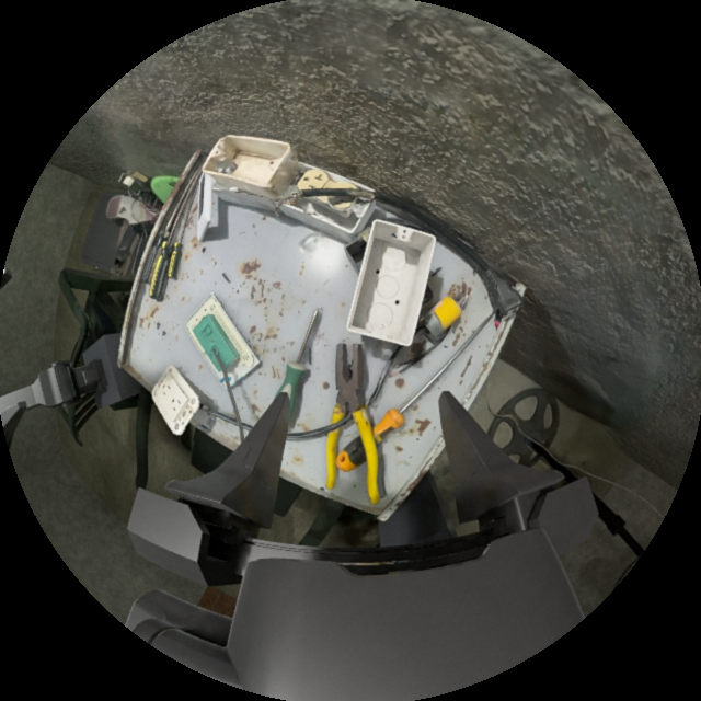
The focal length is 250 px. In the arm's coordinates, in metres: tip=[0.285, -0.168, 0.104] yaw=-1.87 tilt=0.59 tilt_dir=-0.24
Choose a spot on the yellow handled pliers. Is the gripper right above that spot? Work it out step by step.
Yellow handled pliers: at (347, 392)
Going straight down, the gripper lands at: (362, 352)
Error right in the image ≈ -0.018 m
Error up in the image ≈ -0.044 m
Image right, in the arm's axes = (cos(yaw), sin(yaw)) = (cos(-1.87), sin(-1.87)) = (-0.295, -0.956)
Image up, in the arm's axes = (-sin(yaw), cos(yaw)) = (0.956, -0.295)
Move = error right × image right + error up × image up = -0.018 × (-0.295, -0.956) + (-0.044) × (0.956, -0.295) = (-0.037, 0.030) m
Goal = tip + move = (0.285, -0.168) + (-0.037, 0.030) = (0.248, -0.138) m
Length of the move = √((-0.037)² + 0.030²) = 0.048 m
Lined up (within 0.02 m)? 0.048 ≥ 0.02, so no
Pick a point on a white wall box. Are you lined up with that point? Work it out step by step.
White wall box: at (382, 290)
Going straight down, the gripper lands at: (362, 352)
Error right in the image ≈ 0.021 m
Error up in the image ≈ 0.072 m
Image right, in the arm's axes = (cos(yaw), sin(yaw)) = (cos(-1.87), sin(-1.87)) = (-0.295, -0.956)
Image up, in the arm's axes = (-sin(yaw), cos(yaw)) = (0.956, -0.295)
Move = error right × image right + error up × image up = 0.021 × (-0.295, -0.956) + 0.072 × (0.956, -0.295) = (0.063, -0.041) m
Goal = tip + move = (0.285, -0.168) + (0.063, -0.041) = (0.348, -0.209) m
Length of the move = √(0.063² + (-0.041)²) = 0.075 m
Lined up (within 0.02 m)? 0.075 ≥ 0.02, so no
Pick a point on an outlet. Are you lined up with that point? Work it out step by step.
Outlet: at (228, 352)
Going straight down, the gripper lands at: (362, 352)
Error right in the image ≈ -0.172 m
Error up in the image ≈ 0.004 m
Image right, in the arm's axes = (cos(yaw), sin(yaw)) = (cos(-1.87), sin(-1.87)) = (-0.295, -0.956)
Image up, in the arm's axes = (-sin(yaw), cos(yaw)) = (0.956, -0.295)
Move = error right × image right + error up × image up = -0.172 × (-0.295, -0.956) + 0.004 × (0.956, -0.295) = (0.055, 0.163) m
Goal = tip + move = (0.285, -0.168) + (0.055, 0.163) = (0.340, -0.005) m
Length of the move = √(0.055² + 0.163²) = 0.172 m
Lined up (within 0.02 m)? 0.172 ≥ 0.02, so no
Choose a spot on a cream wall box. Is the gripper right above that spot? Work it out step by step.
Cream wall box: at (242, 163)
Going straight down, the gripper lands at: (362, 352)
Error right in the image ≈ -0.150 m
Error up in the image ≈ 0.248 m
Image right, in the arm's axes = (cos(yaw), sin(yaw)) = (cos(-1.87), sin(-1.87)) = (-0.295, -0.956)
Image up, in the arm's axes = (-sin(yaw), cos(yaw)) = (0.956, -0.295)
Move = error right × image right + error up × image up = -0.150 × (-0.295, -0.956) + 0.248 × (0.956, -0.295) = (0.281, 0.070) m
Goal = tip + move = (0.285, -0.168) + (0.281, 0.070) = (0.566, -0.098) m
Length of the move = √(0.281² + 0.070²) = 0.290 m
Lined up (within 0.02 m)? 0.290 ≥ 0.02, so no
